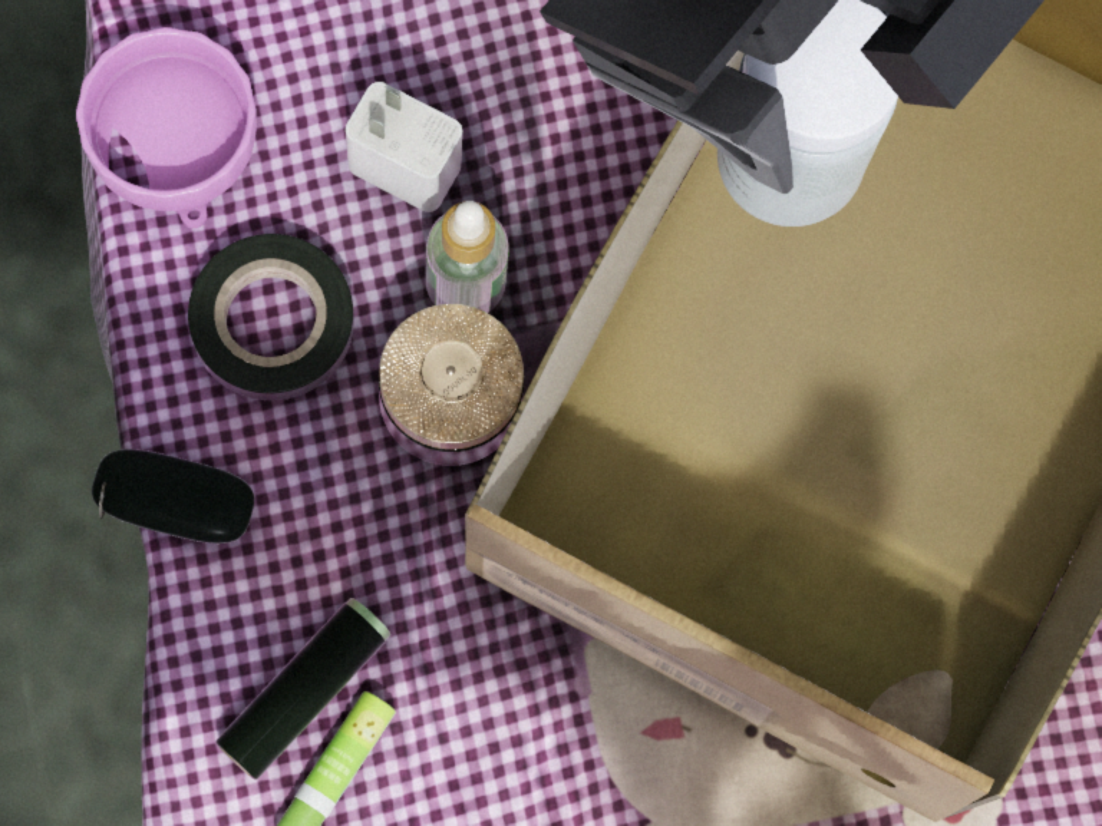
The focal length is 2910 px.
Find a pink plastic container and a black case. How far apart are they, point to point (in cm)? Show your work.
Pink plastic container: pixel (187, 118), depth ≈ 114.4 cm
Black case: pixel (172, 505), depth ≈ 109.6 cm
Difference across the image ≈ 15.1 cm
Depth difference = 114.4 − 109.6 = 4.8 cm
Straight-line distance = √(difference across the image² + depth difference²) = √(15.1² + 4.8²) = 15.8 cm
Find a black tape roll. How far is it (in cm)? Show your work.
Location: (274, 382)
Edge pixels: (188, 316), (354, 316)
Size in the image = 354 − 188 = 166 px
Physical size ≈ 6.4 cm
Distance from the camera = focal length × physical size / size in the image = 2910 × 6.4 / 166 = 112.2 cm
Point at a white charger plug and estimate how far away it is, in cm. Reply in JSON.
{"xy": [409, 165], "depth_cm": 109.4}
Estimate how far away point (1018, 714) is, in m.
1.026
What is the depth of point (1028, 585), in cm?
109.5
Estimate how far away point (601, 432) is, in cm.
111.2
